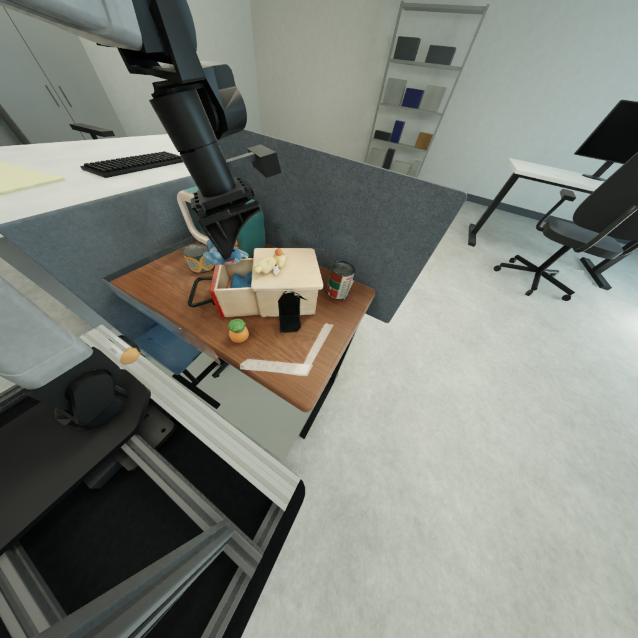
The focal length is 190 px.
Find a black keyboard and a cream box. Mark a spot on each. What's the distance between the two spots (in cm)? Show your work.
Black keyboard: at (157, 161), depth: about 83.7 cm
Cream box: at (297, 268), depth: about 43.3 cm
Difference in the image plane: about 86.9 cm
Depth difference = 83.7 - 43.3 = 40.4 cm
Distance = sqrt(difference in the image plane^2 + depth difference^2) = sqrt(86.9^2 + 40.4^2) = 95.8 cm
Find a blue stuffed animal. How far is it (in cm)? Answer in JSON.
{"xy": [215, 261], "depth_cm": 36.4}
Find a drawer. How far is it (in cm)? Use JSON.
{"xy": [233, 307], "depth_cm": 43.0}
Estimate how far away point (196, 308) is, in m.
0.457
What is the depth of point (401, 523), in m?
0.734
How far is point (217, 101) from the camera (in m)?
0.256
